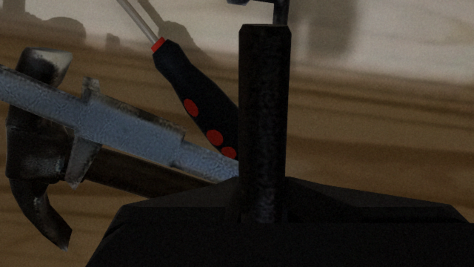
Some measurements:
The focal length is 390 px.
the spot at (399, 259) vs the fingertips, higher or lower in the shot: Lower.
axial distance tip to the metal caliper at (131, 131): 8.8cm.
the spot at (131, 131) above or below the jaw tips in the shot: Above.
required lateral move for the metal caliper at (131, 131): Left.
